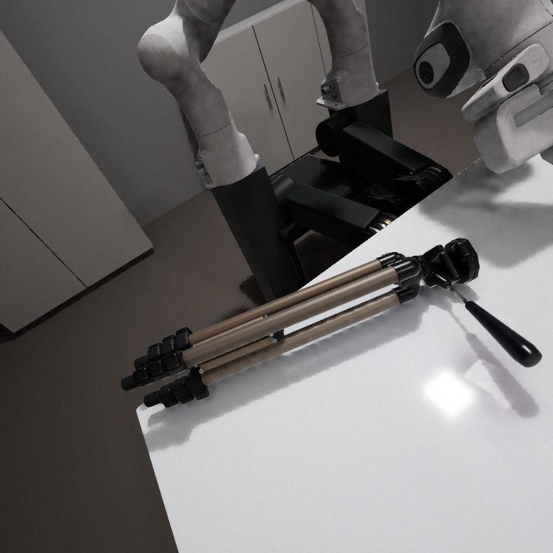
Input: Which is the more distant of the spot at (489, 14) and the spot at (136, 430)? Reply in plain English.
Output: The spot at (136, 430) is farther.
Input: How far off is the tripod at (250, 333) from whoever took this picture? Use mm. Reply in plain English.
Output: Roughly 404 mm.
Input: Checking: how far is the spot at (533, 102) from my camera right now? Use mm. Reply in plain English.
Output: Approximately 409 mm.
Input: Calculate the distance from the tripod at (250, 333) to the spot at (416, 272). Use mm. Reply in plain English.
Output: approx 207 mm
